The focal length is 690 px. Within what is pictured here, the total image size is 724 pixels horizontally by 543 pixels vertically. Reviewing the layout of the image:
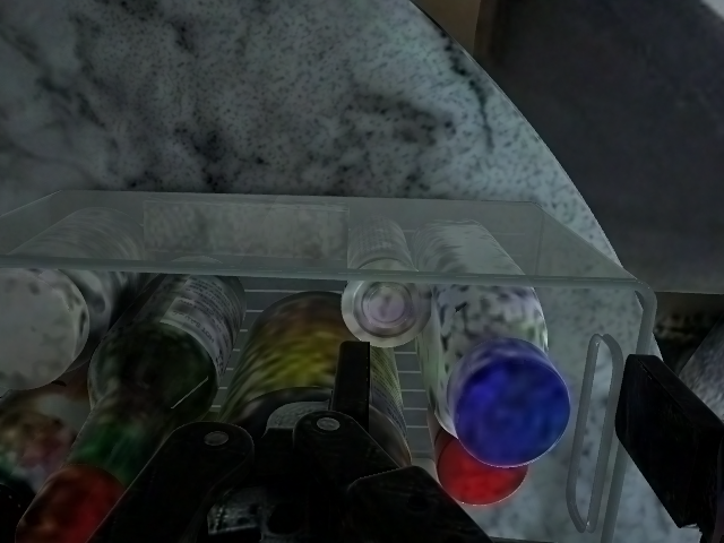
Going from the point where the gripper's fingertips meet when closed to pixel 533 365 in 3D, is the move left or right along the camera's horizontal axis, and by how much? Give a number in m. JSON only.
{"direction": "right", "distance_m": 0.023}

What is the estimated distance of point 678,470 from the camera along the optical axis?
0.14 meters

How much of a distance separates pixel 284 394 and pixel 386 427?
38 mm

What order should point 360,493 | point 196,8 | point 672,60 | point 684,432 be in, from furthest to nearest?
point 672,60
point 196,8
point 684,432
point 360,493

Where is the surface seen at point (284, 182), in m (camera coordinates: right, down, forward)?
(-0.038, -0.043, 0.340)

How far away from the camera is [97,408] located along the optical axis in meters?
0.23

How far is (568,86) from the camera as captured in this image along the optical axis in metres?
0.61

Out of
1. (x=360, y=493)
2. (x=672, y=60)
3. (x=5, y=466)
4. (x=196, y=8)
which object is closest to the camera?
(x=360, y=493)

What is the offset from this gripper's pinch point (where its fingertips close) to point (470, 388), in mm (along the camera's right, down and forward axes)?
(3, 12, 49)

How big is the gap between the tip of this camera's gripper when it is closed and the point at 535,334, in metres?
0.07

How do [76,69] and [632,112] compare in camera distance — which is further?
[632,112]

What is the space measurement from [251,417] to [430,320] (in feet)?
0.25

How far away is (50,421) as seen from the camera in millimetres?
260

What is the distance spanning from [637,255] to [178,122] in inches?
18.82

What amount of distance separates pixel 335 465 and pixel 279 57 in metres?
0.25

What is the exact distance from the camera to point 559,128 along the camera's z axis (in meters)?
0.61

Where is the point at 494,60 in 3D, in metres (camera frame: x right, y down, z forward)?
(0.113, -0.180, 0.592)

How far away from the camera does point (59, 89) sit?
32.3 cm

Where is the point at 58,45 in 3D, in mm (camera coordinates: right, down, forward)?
(-139, -103, 317)

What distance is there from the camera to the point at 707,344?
3.829 ft

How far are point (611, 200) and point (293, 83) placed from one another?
404 mm

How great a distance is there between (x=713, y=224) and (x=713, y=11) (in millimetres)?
189

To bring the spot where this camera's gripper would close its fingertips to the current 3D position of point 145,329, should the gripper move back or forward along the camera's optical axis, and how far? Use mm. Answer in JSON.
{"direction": "forward", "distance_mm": 85}

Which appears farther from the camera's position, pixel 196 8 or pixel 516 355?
pixel 196 8

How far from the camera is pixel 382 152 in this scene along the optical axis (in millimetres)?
336

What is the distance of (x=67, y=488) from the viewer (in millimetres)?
182

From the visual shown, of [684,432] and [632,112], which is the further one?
[632,112]
